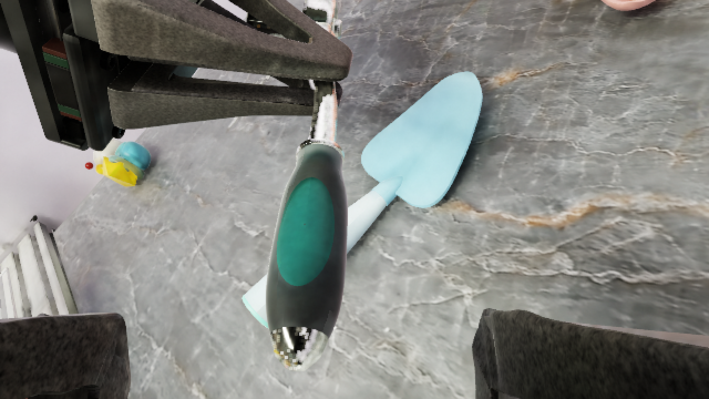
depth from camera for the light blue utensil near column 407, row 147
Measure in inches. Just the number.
11

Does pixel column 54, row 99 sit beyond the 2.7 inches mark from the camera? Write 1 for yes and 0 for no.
1

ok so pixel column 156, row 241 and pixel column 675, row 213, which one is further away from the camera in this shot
pixel column 156, row 241

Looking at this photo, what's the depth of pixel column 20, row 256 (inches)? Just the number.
22

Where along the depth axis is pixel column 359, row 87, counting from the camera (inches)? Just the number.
14

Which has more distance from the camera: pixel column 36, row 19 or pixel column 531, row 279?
pixel column 531, row 279

